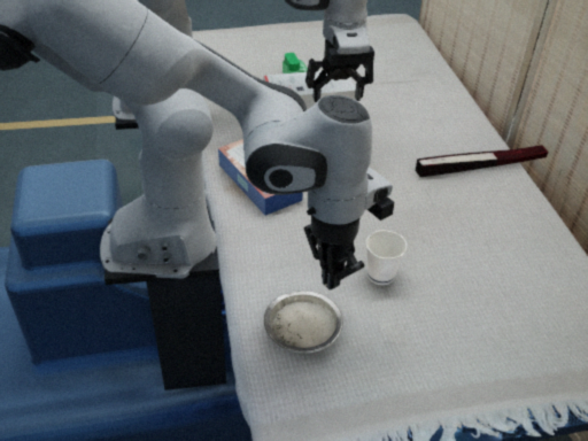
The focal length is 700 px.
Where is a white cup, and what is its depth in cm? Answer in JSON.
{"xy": [385, 253], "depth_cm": 133.0}
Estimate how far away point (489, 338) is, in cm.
122.9
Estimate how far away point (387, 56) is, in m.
1.95
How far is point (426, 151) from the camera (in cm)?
162.9
